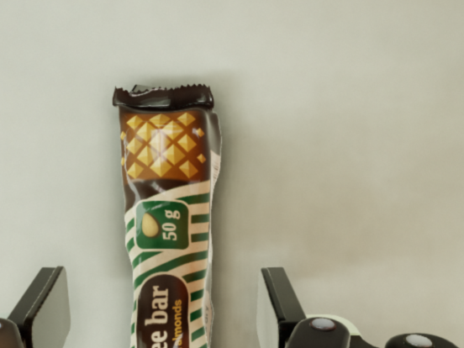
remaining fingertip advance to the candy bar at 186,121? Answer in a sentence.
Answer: Along the tool axis, the candy bar sits beyond the tool tip by 0.019 metres.
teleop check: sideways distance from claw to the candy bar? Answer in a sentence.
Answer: The side offset from the fingertips to the candy bar works out to 0.007 metres right.
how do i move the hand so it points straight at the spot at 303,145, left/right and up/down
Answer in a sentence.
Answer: The sideways and vertical offset from the gripper's axis to the spot at 303,145 is 0.048 metres right and 0.038 metres up.
